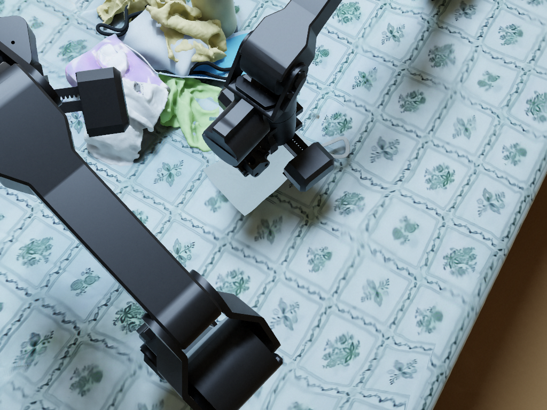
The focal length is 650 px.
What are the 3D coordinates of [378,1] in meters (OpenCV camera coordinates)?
(0.178, -0.345, 1.101)

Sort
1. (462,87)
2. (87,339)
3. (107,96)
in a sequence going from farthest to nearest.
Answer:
(462,87), (87,339), (107,96)

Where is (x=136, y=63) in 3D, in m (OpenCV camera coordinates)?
(-0.207, -0.215, 0.984)

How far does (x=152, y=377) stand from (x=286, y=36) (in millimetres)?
473

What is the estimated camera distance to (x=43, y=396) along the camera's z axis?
84.9 cm

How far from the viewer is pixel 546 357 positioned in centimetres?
147.1

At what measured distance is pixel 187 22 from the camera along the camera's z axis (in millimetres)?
990

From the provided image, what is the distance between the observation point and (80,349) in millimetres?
874

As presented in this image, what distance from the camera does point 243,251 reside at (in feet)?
3.054

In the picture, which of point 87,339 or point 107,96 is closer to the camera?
point 107,96

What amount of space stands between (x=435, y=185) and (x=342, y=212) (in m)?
0.148

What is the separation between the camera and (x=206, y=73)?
104.0 cm

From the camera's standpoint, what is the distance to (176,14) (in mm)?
1000

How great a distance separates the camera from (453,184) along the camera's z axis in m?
0.975

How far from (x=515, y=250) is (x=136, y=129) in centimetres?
102.4

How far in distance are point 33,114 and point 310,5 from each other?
0.383 meters

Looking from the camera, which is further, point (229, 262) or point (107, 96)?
point (229, 262)
